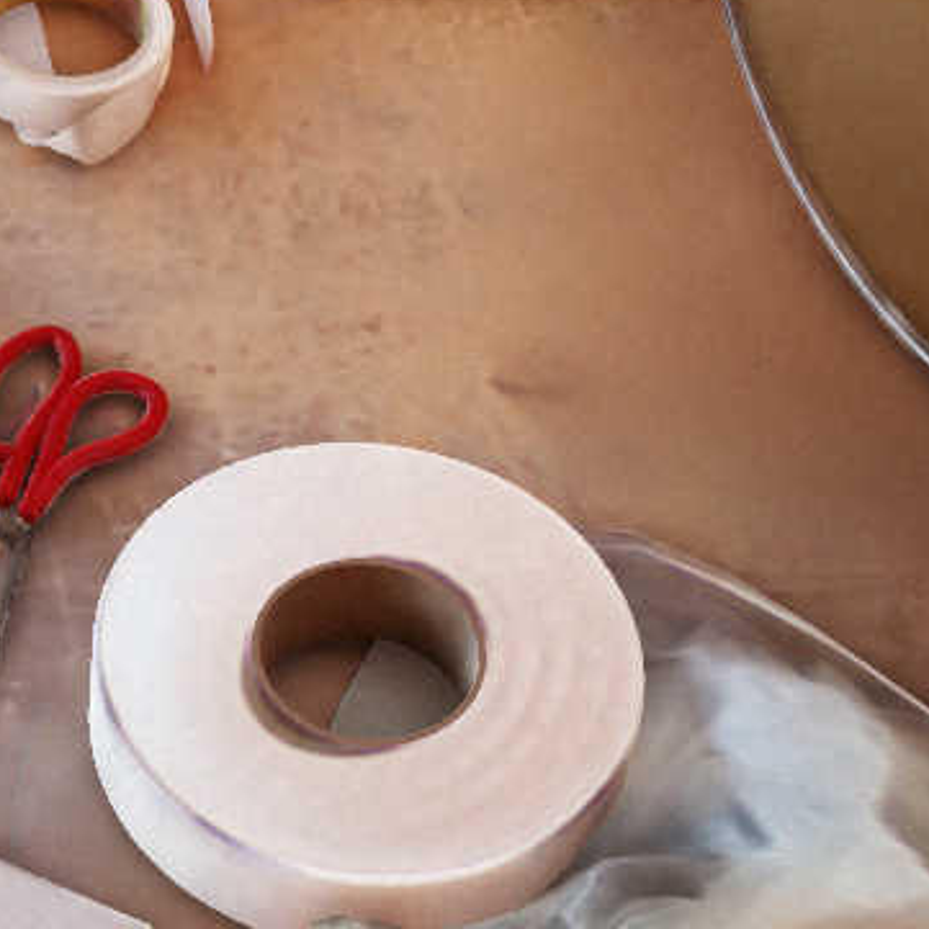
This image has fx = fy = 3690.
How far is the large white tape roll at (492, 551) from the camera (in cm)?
141.0
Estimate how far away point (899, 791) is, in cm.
140.1
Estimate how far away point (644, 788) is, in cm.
141.5
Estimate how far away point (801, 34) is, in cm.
158.3
